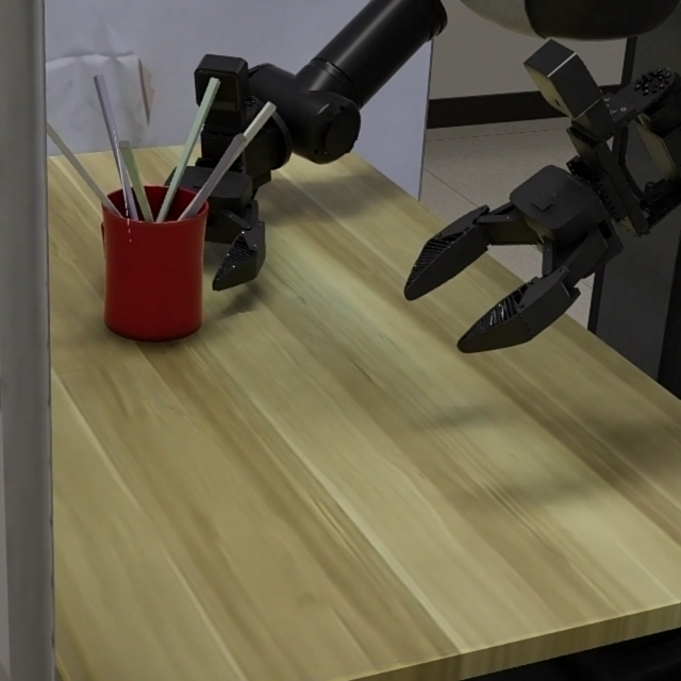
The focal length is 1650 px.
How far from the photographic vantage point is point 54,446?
1.283 meters

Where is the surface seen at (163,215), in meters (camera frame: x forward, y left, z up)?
(1.478, 0.158, 0.112)

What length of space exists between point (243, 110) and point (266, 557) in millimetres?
588

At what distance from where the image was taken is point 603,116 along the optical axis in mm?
1238

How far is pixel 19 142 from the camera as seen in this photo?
73.5 cm

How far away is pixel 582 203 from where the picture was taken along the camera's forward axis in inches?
49.12

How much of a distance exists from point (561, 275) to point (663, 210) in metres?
0.133

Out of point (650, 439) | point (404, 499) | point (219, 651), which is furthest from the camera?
point (650, 439)

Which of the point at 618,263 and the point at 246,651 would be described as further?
the point at 618,263

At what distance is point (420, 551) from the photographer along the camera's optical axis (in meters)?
1.178

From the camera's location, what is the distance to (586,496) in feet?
4.142

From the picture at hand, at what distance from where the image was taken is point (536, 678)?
1809mm

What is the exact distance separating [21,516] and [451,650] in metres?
0.361

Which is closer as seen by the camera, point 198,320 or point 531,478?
point 531,478

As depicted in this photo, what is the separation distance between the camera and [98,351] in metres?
1.438

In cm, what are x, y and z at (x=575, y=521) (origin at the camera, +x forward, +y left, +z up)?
(122.7, -17.4, -13.5)

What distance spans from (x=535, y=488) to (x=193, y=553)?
10.95 inches
